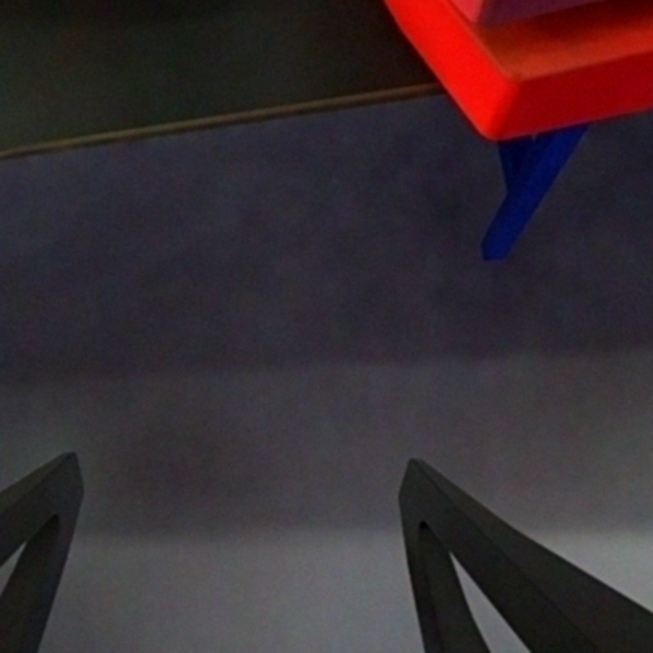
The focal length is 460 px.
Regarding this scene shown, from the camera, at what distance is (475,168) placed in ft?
3.759

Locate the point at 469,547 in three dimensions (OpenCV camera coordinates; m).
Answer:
(0.024, 0.040, 0.083)

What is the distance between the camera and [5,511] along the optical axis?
7.1 cm

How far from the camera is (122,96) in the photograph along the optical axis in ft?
0.531

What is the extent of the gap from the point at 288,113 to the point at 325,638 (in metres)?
0.860

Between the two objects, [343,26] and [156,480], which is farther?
[156,480]

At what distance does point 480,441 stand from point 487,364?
5.98 inches

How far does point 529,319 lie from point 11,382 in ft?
3.668

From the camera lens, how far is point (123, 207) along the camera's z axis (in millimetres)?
1137

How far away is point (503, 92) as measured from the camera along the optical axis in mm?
134

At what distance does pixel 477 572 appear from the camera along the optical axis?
8.0 centimetres

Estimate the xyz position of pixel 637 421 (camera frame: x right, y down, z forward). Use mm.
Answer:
(540, 184, 913)

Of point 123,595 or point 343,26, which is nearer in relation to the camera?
point 343,26

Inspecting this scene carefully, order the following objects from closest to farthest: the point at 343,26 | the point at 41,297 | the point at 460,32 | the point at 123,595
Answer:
1. the point at 460,32
2. the point at 343,26
3. the point at 123,595
4. the point at 41,297

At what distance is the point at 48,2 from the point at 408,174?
3.352 feet

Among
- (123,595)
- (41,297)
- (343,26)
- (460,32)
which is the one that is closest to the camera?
(460,32)

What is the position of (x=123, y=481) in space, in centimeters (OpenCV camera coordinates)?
(-42.0, 32.3, 86.4)

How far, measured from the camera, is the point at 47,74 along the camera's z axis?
16.8cm

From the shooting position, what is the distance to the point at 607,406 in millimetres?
925

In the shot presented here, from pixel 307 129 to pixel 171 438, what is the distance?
811mm

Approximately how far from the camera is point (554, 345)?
3.196 feet

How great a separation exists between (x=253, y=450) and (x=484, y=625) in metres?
0.497

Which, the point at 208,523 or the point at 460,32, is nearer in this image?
the point at 460,32
